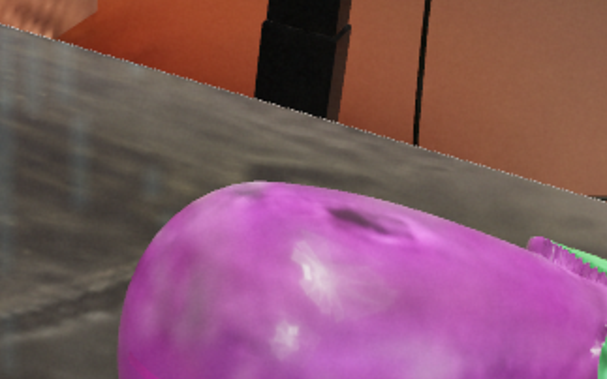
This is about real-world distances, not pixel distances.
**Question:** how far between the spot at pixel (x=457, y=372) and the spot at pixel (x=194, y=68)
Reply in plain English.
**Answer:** Roughly 189.3 cm in a straight line.

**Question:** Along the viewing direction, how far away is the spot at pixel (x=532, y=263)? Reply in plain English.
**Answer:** It's 17.5 cm away.

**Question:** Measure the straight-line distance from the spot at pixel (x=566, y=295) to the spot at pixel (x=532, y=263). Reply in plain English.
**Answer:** Approximately 0.6 cm.

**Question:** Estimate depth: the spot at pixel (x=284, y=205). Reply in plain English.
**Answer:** The depth is 15.9 cm.

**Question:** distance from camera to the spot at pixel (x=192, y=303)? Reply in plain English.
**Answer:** I'd estimate 15.4 cm.

